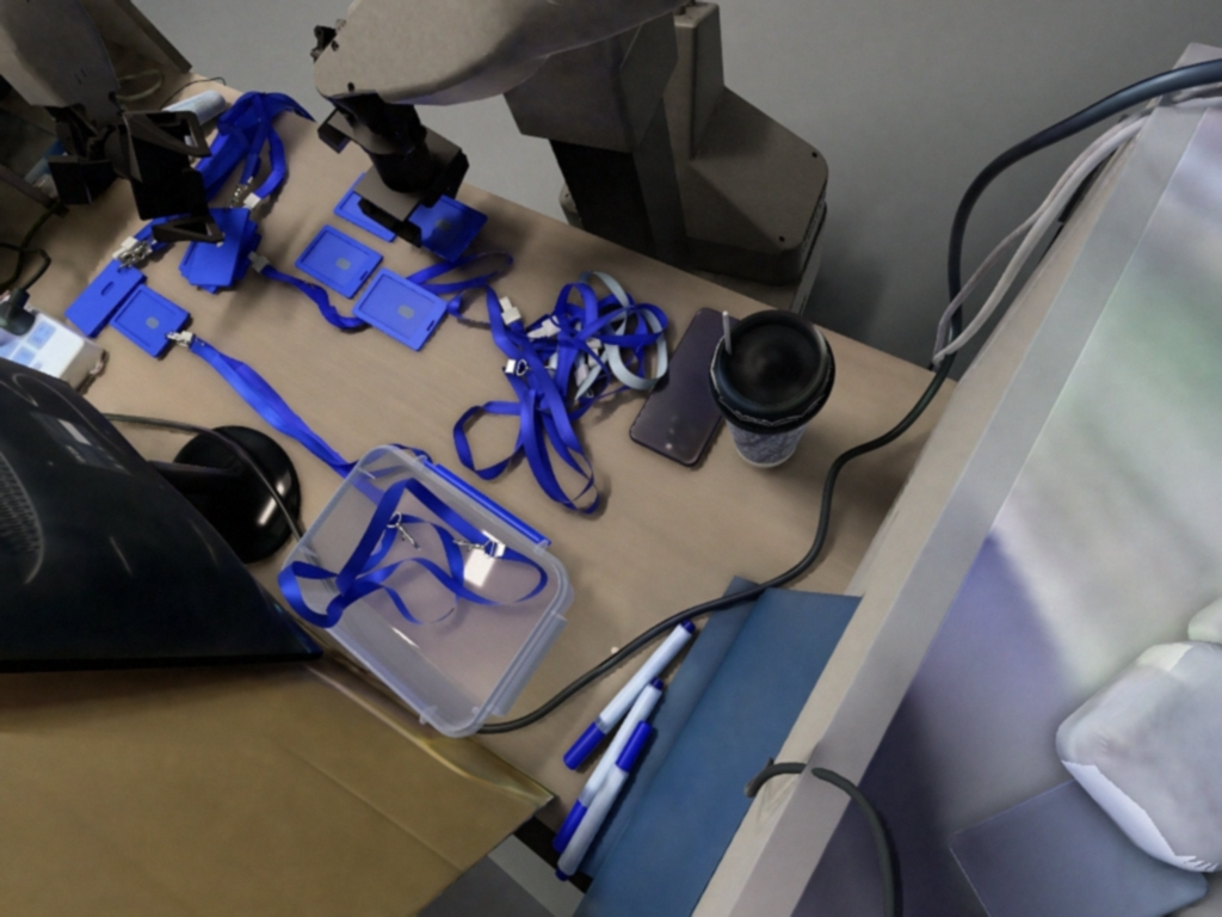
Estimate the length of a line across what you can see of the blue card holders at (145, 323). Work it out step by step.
Real size ~ 6.9 cm
Edges: (132, 342), (164, 299)
Apparent size = sqrt((164 - 132)**2 + (342 - 299)**2) = 54 px
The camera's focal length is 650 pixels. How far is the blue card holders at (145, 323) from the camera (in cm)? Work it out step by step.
Depth = focal length * real size / apparent size = 650 * 6.9 / 54 = 83.1 cm
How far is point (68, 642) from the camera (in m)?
0.39
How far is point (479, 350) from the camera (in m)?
0.74
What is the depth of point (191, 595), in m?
0.51
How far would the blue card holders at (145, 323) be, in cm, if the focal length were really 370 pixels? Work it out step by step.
Depth = focal length * real size / apparent size = 370 * 6.9 / 54 = 47.3 cm
